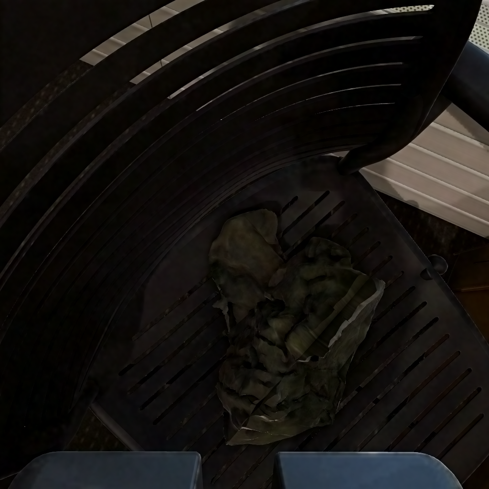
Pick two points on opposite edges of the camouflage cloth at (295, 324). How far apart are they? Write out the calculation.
Actual size: about 19.0 cm
Edges: (228, 328), (371, 320)
Size in pixels = sqrt((371 - 228)^2 + (328 - 320)^2) = 143 px
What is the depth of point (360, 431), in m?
0.537
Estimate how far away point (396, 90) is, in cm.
36.1
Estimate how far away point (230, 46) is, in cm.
25.7
